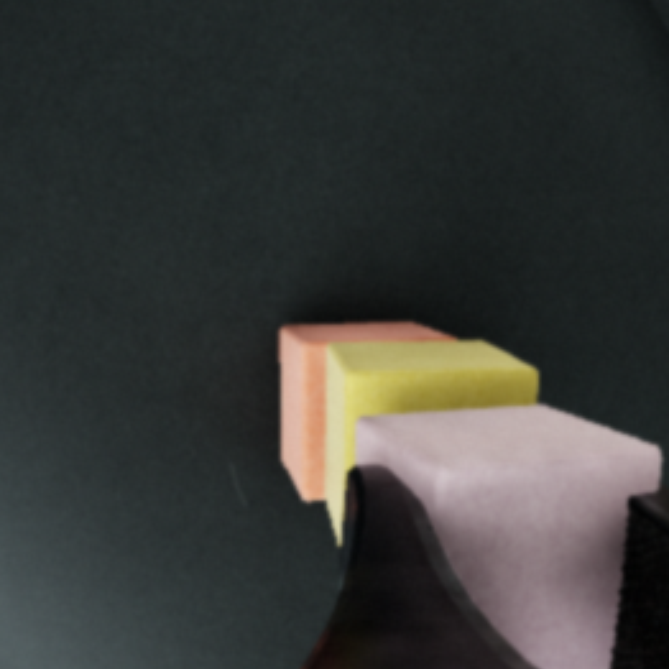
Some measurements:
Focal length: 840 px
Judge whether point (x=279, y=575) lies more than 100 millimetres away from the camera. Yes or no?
yes
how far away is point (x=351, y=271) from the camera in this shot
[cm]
20.8 centimetres
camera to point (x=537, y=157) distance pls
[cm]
21.4 centimetres
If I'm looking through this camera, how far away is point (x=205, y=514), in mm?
208 millimetres
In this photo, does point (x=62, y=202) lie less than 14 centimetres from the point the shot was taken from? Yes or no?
no
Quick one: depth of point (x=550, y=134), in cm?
21.4 centimetres
